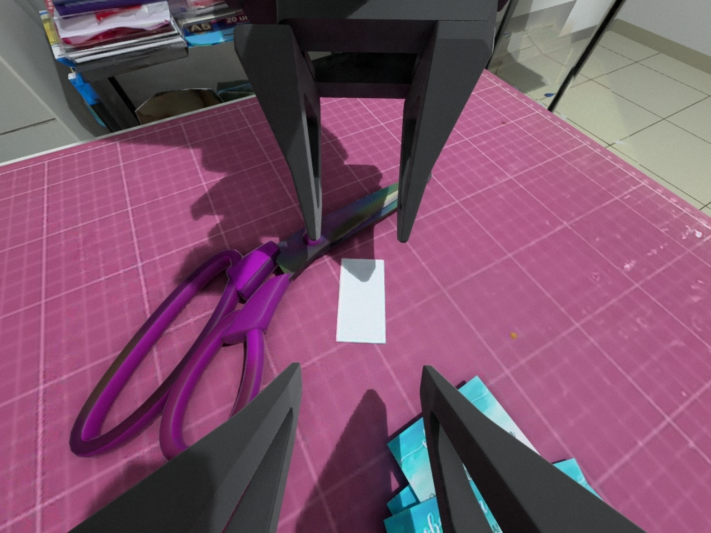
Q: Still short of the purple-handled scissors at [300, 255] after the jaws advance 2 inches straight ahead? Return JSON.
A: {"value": true}
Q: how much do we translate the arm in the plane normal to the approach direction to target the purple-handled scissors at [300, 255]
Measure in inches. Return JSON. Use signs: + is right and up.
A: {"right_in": -1.4, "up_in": 0.8}
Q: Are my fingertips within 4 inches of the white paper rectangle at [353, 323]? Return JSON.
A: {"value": true}
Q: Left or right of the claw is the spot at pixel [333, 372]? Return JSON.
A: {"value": "left"}
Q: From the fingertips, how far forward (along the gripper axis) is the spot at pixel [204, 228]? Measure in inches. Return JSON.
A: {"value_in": 3.7}
